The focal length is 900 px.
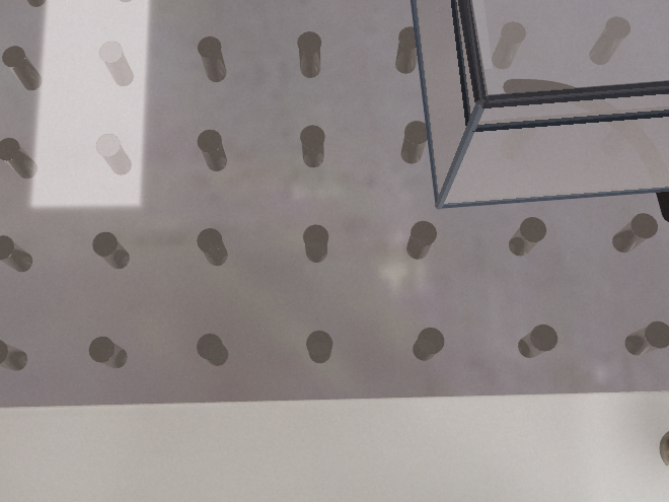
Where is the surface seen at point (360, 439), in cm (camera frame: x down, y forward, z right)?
(4.0, 19.4, 0.5)

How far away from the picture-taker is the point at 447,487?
0.630 ft

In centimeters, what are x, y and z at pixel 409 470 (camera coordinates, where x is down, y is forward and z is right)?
(4.6, 19.3, 1.6)

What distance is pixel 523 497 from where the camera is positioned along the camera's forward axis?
0.192 meters

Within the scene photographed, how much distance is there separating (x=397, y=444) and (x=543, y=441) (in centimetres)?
3.1

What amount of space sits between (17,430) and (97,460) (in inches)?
0.76

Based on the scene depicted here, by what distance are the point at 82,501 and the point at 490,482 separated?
8.7 cm

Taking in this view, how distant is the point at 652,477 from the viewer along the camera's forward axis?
19.3cm

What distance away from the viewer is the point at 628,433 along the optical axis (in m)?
0.195

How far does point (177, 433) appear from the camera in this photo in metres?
0.194

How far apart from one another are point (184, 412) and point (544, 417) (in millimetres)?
77

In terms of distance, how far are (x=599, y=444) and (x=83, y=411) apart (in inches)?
4.36

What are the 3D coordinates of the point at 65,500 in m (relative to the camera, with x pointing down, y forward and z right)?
(0.054, 0.190, -0.058)

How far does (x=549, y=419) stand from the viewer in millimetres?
196

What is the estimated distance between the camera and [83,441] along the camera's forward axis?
0.634ft

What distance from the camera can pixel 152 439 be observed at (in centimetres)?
19.3

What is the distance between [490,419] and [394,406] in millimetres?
20

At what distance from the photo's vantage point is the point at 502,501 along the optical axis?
192 mm
